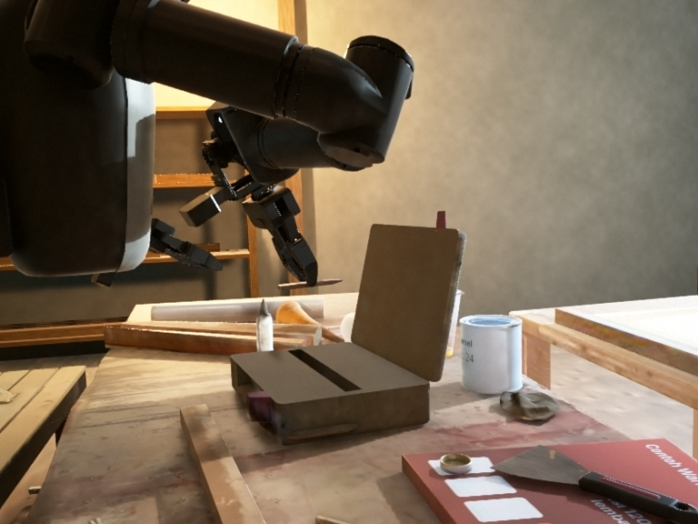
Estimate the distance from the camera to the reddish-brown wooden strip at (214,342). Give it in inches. 59.0 inches.
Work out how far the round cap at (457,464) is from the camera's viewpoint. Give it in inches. 31.3 inches.
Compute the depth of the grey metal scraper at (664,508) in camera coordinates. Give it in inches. 25.4 inches.
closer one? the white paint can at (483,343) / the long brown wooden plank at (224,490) The long brown wooden plank.
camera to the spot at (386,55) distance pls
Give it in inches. 26.4 inches.
